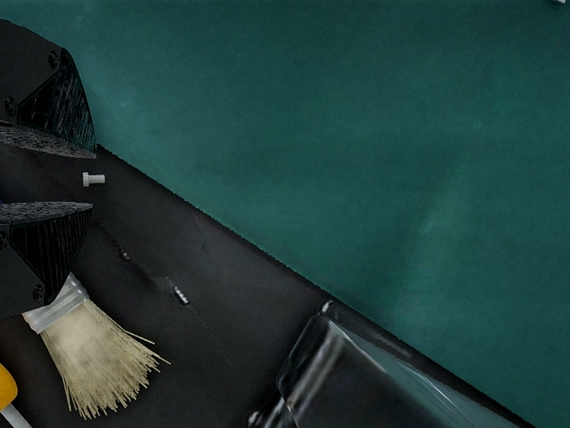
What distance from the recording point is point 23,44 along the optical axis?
5.11 inches

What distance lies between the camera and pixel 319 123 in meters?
0.231

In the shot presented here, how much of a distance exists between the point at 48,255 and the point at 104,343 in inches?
2.83

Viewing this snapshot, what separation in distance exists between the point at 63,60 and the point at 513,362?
23.0 centimetres

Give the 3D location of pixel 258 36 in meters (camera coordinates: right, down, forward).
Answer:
(-0.011, -0.074, 0.224)

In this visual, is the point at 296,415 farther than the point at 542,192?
No

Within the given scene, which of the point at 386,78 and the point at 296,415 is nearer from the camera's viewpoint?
the point at 296,415

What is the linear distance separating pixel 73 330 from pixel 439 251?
0.160 metres

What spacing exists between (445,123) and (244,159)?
0.092 meters

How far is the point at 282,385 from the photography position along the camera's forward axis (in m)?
0.219

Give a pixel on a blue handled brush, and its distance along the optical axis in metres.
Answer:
(88, 364), 0.210 metres

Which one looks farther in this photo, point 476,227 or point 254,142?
point 476,227

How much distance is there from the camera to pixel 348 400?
6.49 inches

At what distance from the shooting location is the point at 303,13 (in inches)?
8.93

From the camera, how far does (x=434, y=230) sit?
0.244 meters

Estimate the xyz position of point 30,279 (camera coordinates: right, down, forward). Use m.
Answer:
(-0.069, 0.018, 0.142)

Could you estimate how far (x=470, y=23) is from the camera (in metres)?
0.242

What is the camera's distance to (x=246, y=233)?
227 mm
